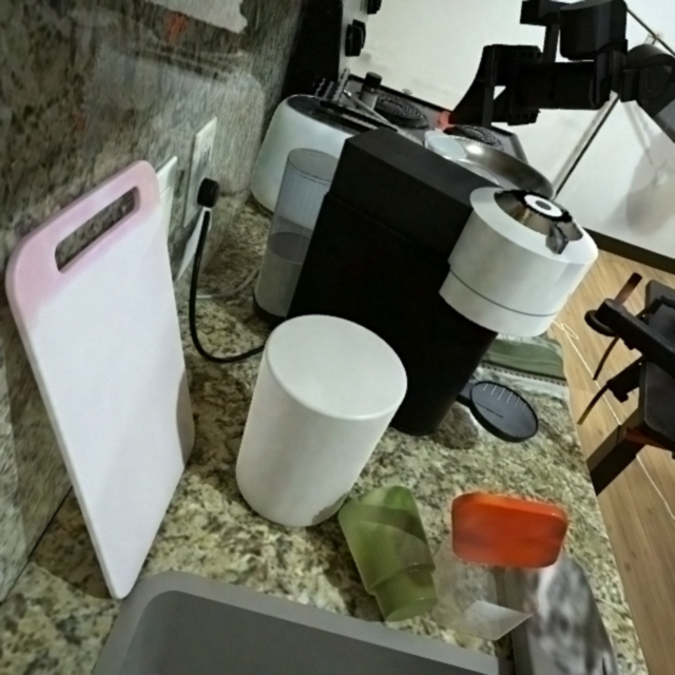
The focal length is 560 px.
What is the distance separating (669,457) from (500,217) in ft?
7.17

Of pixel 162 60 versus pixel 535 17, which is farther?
pixel 535 17

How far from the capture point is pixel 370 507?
0.53 metres

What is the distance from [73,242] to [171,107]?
0.567 feet

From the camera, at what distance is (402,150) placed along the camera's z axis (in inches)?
24.30

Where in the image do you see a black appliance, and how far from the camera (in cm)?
[406, 218], 58.9 cm

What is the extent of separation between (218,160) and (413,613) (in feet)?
1.85

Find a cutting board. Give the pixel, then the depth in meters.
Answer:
[94, 329], 0.374 meters

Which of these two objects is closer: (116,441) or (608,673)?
(116,441)

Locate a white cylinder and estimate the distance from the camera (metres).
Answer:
[310,382], 0.469 metres

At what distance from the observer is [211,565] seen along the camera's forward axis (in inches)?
20.18

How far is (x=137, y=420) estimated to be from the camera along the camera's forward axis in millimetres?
456

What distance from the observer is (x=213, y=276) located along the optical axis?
845mm

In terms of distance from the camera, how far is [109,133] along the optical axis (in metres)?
0.37

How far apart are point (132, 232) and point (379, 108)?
1263mm

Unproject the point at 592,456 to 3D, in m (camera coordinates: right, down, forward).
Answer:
(0.589, 0.274, 1.301)

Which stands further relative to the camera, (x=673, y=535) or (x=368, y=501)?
(x=673, y=535)

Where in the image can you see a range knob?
(354, 34)

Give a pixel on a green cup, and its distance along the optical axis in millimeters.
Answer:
(399, 546), 504 millimeters

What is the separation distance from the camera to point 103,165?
0.38 meters

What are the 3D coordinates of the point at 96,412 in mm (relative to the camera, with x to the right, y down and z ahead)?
(-166, 52, 386)

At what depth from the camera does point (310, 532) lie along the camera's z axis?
56.9 centimetres
